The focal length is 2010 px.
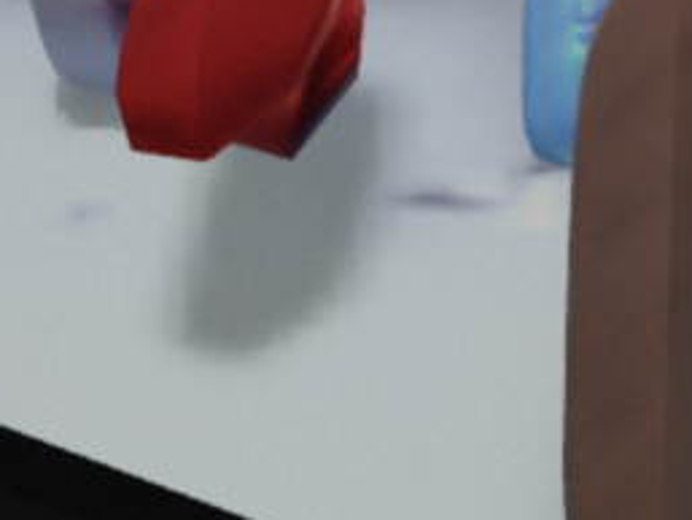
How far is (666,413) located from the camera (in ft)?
1.557

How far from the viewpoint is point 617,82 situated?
0.509 m

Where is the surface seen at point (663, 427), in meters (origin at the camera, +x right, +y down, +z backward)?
(0.074, 0.039, -0.474)

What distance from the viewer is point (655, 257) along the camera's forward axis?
48.3 cm

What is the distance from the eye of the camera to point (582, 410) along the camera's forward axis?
0.490m

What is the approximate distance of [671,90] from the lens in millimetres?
496

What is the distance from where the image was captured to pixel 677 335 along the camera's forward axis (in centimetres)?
47.9

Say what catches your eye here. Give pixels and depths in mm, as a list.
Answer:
- brown packet (677,254): 482 mm

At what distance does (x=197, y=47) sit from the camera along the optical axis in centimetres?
49.9

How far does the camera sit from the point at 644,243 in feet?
1.591

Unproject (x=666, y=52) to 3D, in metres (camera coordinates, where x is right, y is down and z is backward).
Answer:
(0.080, -0.052, -0.502)
